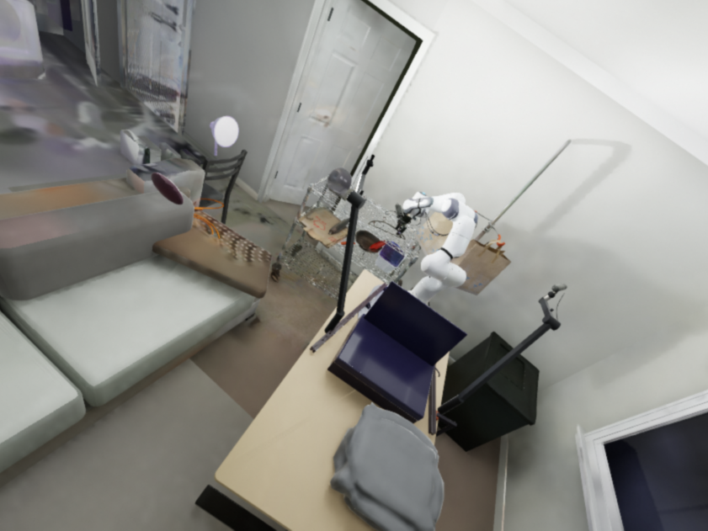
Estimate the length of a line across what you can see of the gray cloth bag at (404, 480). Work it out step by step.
True span ≈ 40.6 cm
Edges: (338, 447), (443, 500)
Apparent span = √((443 − 338)² + (500 − 447)²) = 118 px
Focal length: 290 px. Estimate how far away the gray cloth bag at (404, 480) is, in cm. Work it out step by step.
Depth = focal length × true span / apparent span = 290 × 40.6 / 118 = 99.8 cm
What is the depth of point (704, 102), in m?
1.19
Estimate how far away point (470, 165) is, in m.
2.13
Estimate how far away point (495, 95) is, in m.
1.90
